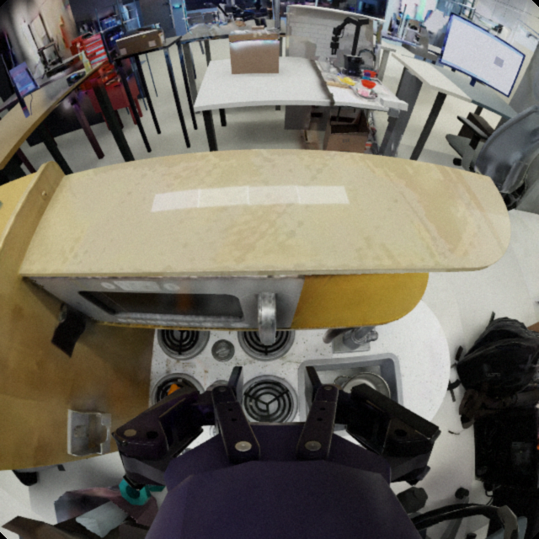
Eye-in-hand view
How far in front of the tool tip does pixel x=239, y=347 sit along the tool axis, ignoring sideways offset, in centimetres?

About 40.0cm

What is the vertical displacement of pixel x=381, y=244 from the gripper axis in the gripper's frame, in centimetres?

10.2cm up

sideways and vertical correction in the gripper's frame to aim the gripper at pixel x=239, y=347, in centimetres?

7.2cm left, 10.1cm down

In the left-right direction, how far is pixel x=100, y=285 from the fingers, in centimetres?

17.5cm left

